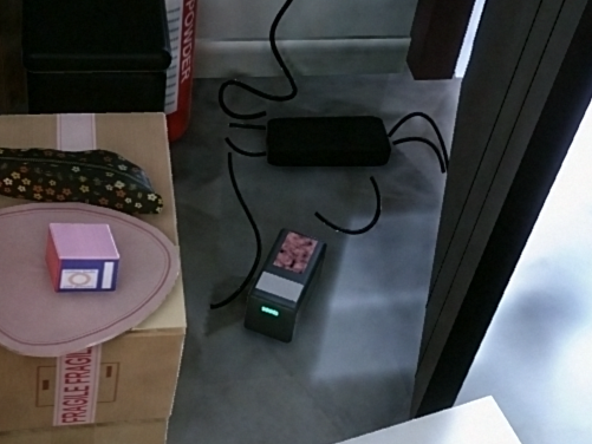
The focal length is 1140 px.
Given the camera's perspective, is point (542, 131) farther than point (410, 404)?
No

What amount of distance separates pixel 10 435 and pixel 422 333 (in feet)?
2.367

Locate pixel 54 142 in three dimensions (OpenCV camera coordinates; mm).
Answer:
(-298, -99, 1395)

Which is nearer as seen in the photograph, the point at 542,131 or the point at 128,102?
the point at 542,131

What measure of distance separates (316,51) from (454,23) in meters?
0.266

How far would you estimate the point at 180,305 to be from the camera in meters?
1.246

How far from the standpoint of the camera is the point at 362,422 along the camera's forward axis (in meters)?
1.695

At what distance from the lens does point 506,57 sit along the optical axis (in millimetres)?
1619

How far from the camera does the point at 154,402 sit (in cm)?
133.1

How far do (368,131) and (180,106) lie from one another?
0.345 metres

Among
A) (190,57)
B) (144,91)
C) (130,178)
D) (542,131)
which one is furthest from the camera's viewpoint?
(190,57)

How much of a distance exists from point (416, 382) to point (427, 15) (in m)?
0.763

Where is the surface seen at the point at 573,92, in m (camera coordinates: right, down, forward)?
(0.283, -0.132, 1.170)

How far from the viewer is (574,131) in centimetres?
120.7

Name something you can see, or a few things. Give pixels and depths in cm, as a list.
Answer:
- patterned pouch (33,175): 129.2 cm

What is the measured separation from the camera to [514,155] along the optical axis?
131.1cm

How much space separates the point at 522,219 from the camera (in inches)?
51.59

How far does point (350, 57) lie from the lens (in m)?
2.200
